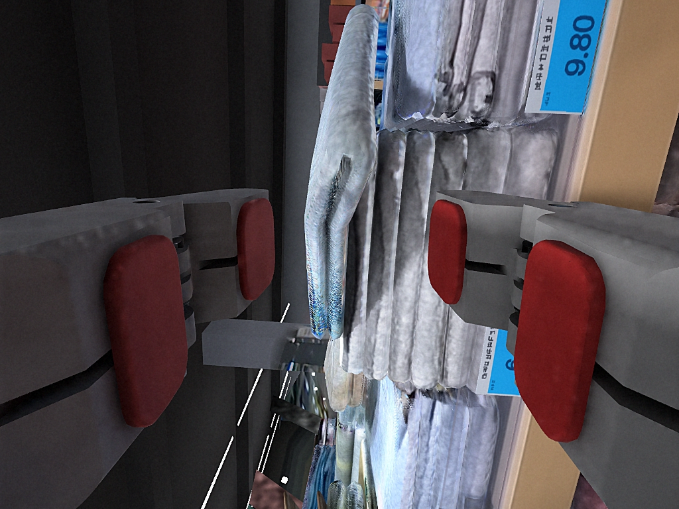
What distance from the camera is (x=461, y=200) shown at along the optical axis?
0.360 feet

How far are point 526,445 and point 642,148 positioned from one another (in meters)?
0.17

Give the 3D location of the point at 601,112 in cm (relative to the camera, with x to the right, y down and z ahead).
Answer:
(12.3, -6.7, 17.8)

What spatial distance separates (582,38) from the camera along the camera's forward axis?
180 millimetres

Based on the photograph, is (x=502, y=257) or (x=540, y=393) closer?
(x=540, y=393)

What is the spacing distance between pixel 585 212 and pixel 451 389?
23.4cm

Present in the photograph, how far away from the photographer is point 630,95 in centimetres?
17.5

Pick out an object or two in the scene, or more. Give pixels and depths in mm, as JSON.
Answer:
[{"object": "pale blue towel", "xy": [429, 23], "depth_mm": 202}]

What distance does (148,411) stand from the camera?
62 millimetres

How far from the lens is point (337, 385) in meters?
0.47

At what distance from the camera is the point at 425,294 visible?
24.2cm

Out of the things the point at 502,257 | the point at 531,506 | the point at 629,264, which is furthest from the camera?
the point at 531,506

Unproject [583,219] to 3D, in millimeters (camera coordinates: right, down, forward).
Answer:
(43, -6, 67)

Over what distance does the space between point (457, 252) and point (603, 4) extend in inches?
6.36

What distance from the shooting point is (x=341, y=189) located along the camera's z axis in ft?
0.57

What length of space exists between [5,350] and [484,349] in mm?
224

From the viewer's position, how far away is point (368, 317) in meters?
0.26

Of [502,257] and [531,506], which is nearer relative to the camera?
[502,257]
